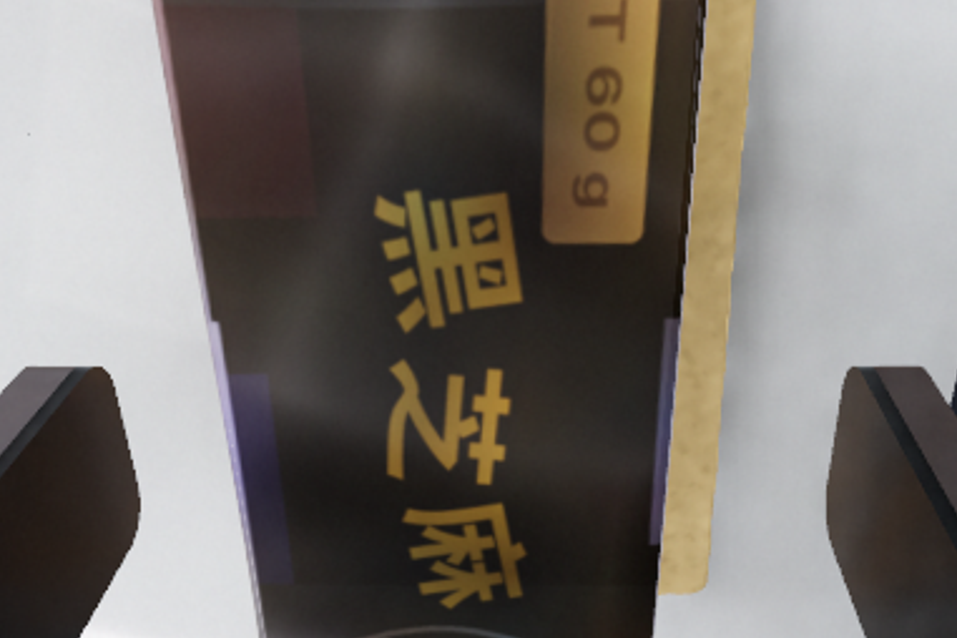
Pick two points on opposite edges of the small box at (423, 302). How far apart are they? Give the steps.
Actual size: about 4.7 cm
Endpoints: (201, 302), (683, 302)
Size in the image = 683 - 201 = 482 px
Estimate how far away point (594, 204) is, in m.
0.097
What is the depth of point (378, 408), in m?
0.108
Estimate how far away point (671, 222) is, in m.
0.098
